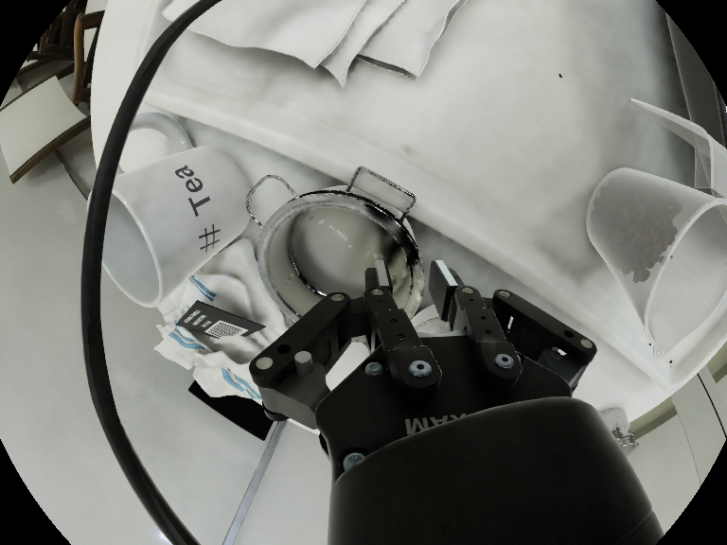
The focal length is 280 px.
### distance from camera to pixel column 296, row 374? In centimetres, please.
around 8.5 centimetres

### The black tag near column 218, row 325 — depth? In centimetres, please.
around 21.0 centimetres

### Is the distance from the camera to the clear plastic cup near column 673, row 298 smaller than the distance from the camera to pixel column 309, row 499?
yes

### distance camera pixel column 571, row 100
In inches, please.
around 4.0 inches

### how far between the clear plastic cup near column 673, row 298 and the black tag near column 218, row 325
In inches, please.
around 13.1 inches

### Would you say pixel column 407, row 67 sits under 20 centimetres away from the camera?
yes

